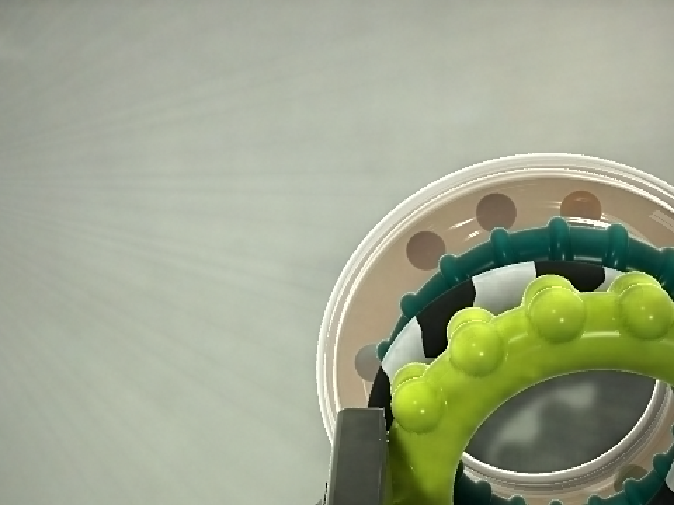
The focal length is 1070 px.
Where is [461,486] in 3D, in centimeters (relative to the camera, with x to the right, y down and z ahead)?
(2.2, 4.1, 19.1)

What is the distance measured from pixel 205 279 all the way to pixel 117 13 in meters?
0.06

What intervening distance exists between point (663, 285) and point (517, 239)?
24 millimetres

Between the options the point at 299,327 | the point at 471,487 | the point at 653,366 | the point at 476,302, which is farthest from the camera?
the point at 299,327

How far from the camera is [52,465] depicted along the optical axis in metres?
0.23

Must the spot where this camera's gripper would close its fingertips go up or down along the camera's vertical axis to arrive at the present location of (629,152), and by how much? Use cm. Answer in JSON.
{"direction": "up", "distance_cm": 5.1}

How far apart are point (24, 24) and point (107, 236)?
4.4 cm

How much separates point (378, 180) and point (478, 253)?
3.6 cm

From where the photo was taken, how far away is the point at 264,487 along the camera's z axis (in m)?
0.23

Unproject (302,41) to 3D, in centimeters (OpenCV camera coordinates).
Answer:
(-0.6, -4.0, 20.2)

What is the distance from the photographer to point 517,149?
0.674 ft

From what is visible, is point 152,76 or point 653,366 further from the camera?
point 152,76

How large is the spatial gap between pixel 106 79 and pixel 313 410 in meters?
0.08

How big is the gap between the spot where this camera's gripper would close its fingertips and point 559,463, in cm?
5.5

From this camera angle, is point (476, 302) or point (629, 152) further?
point (629, 152)

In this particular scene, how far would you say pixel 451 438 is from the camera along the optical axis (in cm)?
15.3

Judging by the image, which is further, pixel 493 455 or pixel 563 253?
pixel 493 455

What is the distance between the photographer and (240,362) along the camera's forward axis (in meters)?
0.22

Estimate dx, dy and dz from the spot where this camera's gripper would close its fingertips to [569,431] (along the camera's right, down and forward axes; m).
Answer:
(0.009, 0.005, 0.052)

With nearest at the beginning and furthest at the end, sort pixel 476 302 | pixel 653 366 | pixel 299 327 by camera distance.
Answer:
pixel 653 366 → pixel 476 302 → pixel 299 327

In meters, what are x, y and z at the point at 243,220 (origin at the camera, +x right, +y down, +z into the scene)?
(-0.018, -0.006, 0.212)

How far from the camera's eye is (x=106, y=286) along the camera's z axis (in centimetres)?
21.7

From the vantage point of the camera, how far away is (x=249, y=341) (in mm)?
218

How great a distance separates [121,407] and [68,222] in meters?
0.04

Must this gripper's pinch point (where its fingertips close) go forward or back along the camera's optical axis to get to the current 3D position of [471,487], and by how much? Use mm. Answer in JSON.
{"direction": "forward", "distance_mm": 24}

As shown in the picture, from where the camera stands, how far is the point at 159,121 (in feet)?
0.68

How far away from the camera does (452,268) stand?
17.9cm
